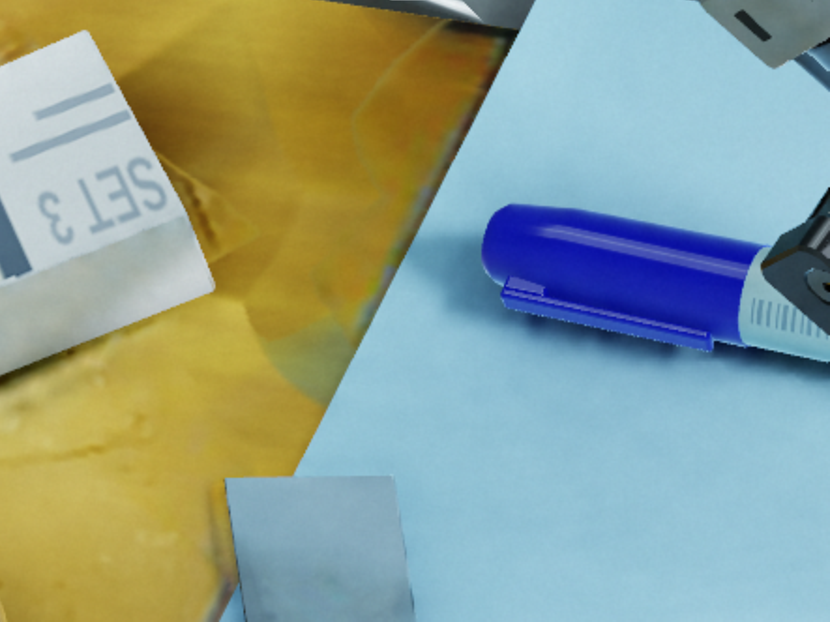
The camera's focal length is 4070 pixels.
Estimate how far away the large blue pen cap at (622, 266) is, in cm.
60.7
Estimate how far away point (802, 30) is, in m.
0.444
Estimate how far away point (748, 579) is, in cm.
59.0
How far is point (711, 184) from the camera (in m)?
0.638
